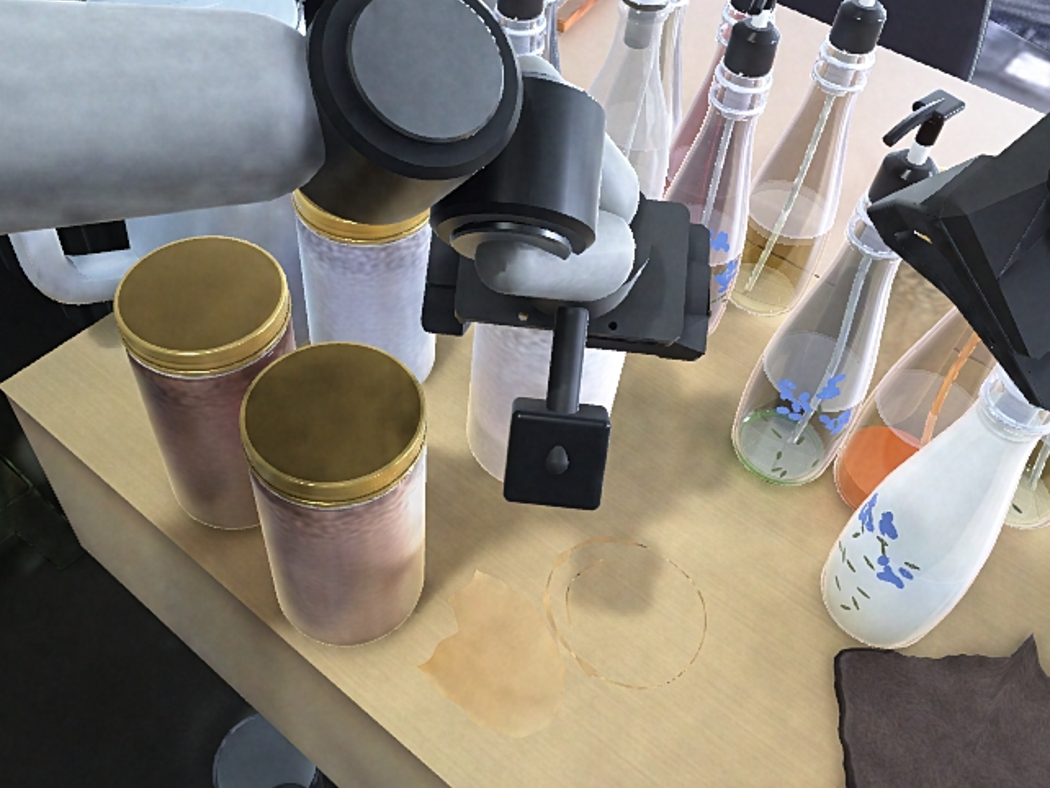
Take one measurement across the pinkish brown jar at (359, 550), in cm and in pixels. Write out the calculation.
Real size ≈ 8.4 cm
Opposite edges: (268, 560), (424, 543)
Size in pixels = √((424 - 268)² + (560 - 543)²) = 157 px
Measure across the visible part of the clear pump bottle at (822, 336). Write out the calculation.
Real size ≈ 5.7 cm
Opposite edges: (786, 318), (874, 362)
Size in pixels = √((874 - 786)² + (362 - 318)²) = 98 px
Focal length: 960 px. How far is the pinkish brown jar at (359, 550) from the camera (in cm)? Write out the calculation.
Distance from the camera = focal length · real size / size in pixels = 960 · 8.4 / 157 = 51.4 cm
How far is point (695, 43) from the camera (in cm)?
104.3
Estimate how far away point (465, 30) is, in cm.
27.2
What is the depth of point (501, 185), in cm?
30.7
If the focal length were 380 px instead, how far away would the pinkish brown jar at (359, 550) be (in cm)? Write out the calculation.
Distance from the camera = focal length · real size / size in pixels = 380 · 8.4 / 157 = 20.3 cm
